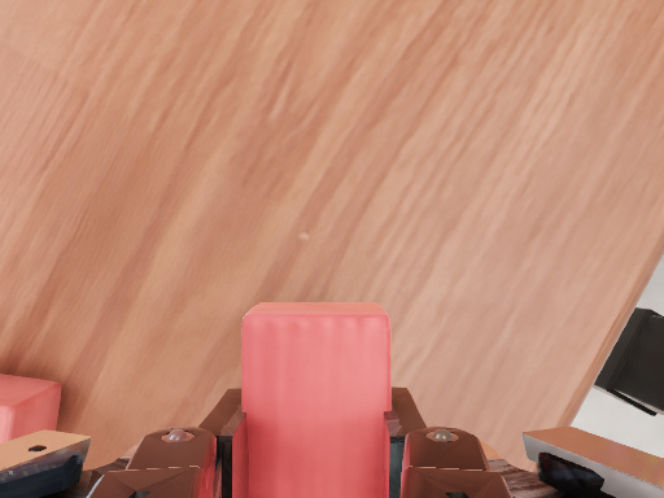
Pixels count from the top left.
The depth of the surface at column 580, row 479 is 8 centimeters.
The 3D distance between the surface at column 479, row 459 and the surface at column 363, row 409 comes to 4 centimeters.
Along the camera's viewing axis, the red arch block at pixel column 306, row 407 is 11 centimeters out.
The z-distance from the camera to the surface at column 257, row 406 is 11 centimeters.
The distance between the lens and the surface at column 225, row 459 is 10 centimeters.
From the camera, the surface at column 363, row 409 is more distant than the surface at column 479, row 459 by 3 centimeters.
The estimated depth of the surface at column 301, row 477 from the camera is 11 centimeters.
